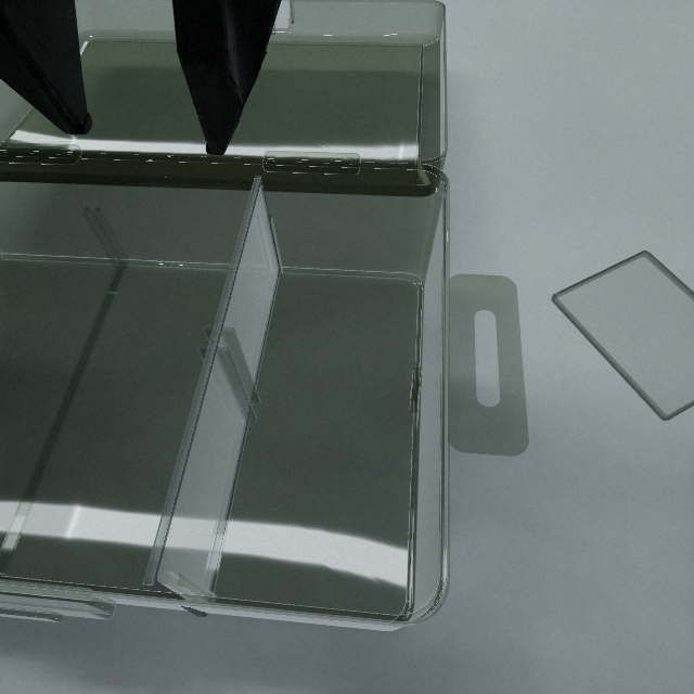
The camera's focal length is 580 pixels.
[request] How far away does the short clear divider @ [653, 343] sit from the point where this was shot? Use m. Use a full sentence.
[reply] The distance from the camera to the short clear divider @ [653, 343] comes out to 0.175 m.
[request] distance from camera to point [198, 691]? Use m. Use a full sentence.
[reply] The distance from the camera to point [198, 691] comes out to 0.131 m.
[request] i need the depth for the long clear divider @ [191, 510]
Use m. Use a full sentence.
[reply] In camera coordinates, the long clear divider @ [191, 510] has a depth of 0.123 m.
